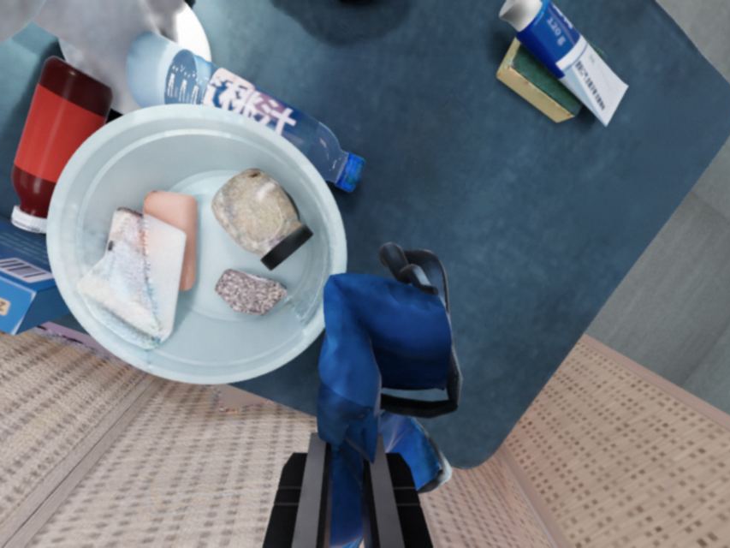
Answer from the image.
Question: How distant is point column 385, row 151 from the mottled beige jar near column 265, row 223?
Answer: 17.9 cm.

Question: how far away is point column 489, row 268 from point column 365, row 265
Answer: 18.7 cm.

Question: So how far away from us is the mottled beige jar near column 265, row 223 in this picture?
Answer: 25.5 cm.

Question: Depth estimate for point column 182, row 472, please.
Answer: 36.1 cm.

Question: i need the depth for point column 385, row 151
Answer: 33.1 cm.

